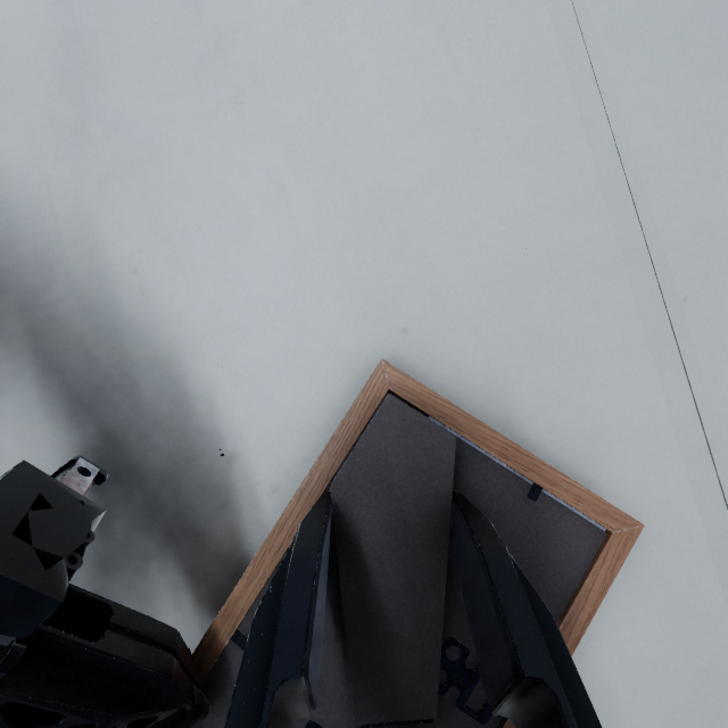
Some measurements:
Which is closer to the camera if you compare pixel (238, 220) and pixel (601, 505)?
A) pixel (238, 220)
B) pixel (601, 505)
B

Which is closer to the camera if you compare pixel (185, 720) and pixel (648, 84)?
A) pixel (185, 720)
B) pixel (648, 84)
A

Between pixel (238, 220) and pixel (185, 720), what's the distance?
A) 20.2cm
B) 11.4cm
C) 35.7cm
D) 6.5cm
A

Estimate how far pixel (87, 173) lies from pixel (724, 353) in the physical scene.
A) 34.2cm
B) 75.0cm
A

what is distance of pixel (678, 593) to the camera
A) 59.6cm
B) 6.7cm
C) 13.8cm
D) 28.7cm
C

